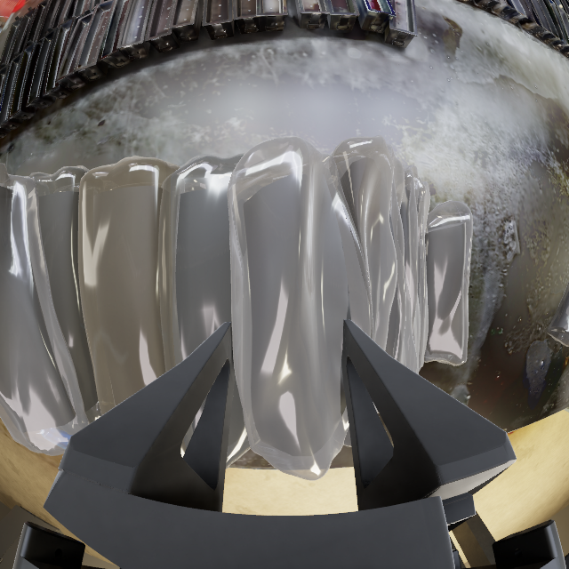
Question: What is the Euclidean distance from the gripper fingertips to the narrow rectangular metal tray located at (91, 71)? Use a full sentence.
Answer: Measured from the fingertips, the narrow rectangular metal tray located at (91, 71) is 363 millimeters away.

